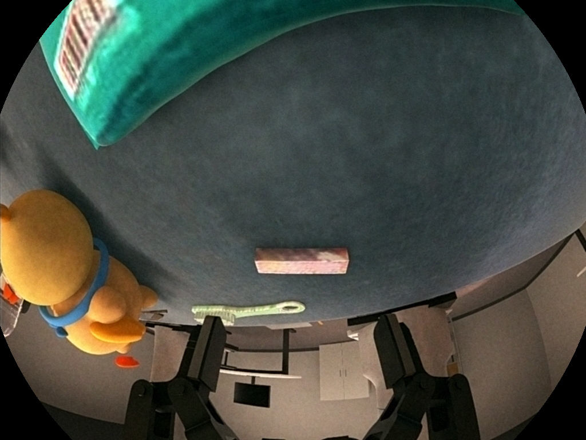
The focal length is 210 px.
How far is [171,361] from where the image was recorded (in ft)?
1.138

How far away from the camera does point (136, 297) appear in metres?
0.176

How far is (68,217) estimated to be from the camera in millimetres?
101

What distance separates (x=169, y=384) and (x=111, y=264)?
6.71 inches

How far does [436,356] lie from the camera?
8.18 inches

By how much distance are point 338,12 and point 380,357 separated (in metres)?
0.143

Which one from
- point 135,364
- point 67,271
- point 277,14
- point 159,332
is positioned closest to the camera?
point 277,14

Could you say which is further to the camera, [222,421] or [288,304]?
[288,304]

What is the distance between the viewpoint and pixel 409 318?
24.3 cm

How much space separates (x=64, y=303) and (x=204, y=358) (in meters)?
0.164

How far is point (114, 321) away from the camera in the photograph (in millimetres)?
126

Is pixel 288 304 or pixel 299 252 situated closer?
pixel 299 252

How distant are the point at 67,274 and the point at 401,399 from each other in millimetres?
222

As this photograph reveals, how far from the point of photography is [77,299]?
0.109 metres

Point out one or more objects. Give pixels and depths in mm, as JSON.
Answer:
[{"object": "yellow duck toy", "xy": [55, 272], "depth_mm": 84}, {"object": "light green brush", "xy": [211, 310], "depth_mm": 246}]

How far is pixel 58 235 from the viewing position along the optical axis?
0.088m

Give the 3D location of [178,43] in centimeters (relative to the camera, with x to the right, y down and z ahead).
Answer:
(-2.6, -4.0, 3.2)

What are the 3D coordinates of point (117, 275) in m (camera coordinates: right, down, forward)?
(-0.176, 0.056, 0.160)
